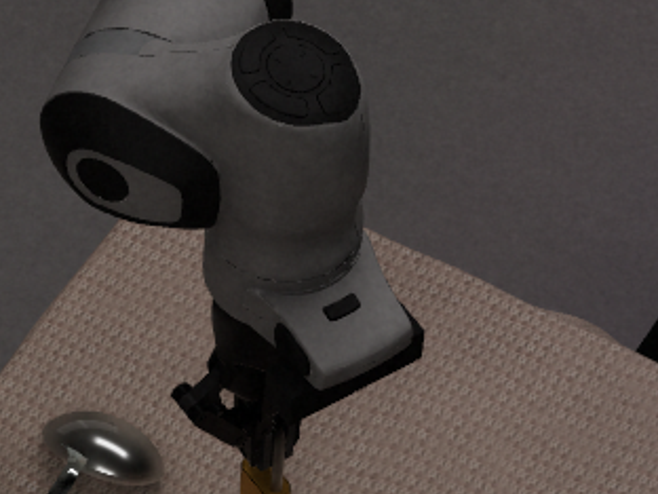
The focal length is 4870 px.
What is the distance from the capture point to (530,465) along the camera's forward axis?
298.3 cm

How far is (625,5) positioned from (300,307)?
160.1cm

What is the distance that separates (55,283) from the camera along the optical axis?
13.172 feet

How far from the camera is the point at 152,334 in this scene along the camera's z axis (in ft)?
9.954

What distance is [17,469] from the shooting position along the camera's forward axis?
296.4cm

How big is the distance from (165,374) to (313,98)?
463 mm

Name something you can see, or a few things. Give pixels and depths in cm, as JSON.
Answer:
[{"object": "silver ladle", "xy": [112, 454], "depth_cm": 293.6}]

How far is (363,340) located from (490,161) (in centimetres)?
145.0

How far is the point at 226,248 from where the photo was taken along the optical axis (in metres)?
2.674

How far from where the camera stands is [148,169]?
2619 mm

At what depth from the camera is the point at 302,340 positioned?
267.1 cm

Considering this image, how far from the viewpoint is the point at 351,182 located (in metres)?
2.629

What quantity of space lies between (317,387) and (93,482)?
1.052ft

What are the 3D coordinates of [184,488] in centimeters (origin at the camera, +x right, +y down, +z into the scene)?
(-8.8, 14.7, 296.0)

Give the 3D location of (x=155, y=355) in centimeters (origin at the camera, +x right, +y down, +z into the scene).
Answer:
(-10.8, 6.7, 302.3)
